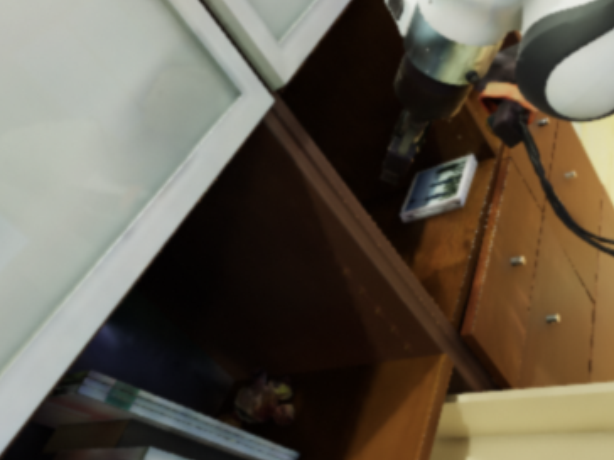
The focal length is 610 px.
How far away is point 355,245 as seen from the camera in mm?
607

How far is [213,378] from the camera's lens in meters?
0.881

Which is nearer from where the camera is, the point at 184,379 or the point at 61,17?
the point at 61,17

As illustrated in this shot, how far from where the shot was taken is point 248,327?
792 mm

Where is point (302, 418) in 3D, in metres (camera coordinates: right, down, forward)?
(-0.004, 0.230, 0.743)

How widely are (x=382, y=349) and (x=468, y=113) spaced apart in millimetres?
387

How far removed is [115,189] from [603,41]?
0.344m

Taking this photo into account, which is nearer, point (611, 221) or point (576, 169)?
point (576, 169)

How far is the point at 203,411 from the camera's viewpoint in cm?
85.6

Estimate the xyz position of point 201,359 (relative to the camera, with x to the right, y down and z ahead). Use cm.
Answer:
(-14.6, 18.4, 87.4)

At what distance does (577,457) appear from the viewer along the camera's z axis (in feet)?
2.012

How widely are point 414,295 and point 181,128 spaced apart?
323mm

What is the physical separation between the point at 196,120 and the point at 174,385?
1.563ft

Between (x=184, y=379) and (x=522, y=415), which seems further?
(x=184, y=379)

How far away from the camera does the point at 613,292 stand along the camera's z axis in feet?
3.780

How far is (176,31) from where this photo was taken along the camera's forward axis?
0.475 meters

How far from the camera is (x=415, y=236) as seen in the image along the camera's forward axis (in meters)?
0.889
